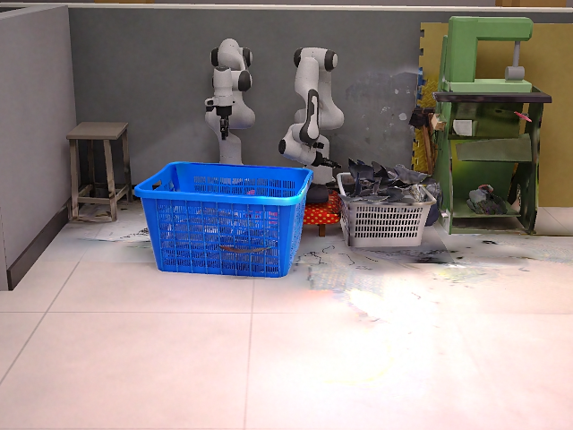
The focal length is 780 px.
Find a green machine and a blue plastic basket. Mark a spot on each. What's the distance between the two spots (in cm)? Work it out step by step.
Green machine: at (465, 107), depth: about 394.0 cm
Blue plastic basket: at (179, 182), depth: about 379.2 cm
Difference in the image plane: about 146.4 cm
Depth difference = 394.0 - 379.2 = 14.8 cm
Total distance = sqrt(difference in the image plane^2 + depth difference^2) = sqrt(146.4^2 + 14.8^2) = 147.1 cm
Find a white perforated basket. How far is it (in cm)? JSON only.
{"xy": [350, 210], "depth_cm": 370.9}
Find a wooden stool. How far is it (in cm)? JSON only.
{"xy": [106, 133], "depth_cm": 400.3}
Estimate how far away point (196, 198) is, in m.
3.257
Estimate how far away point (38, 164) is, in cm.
364.7
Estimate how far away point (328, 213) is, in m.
3.847
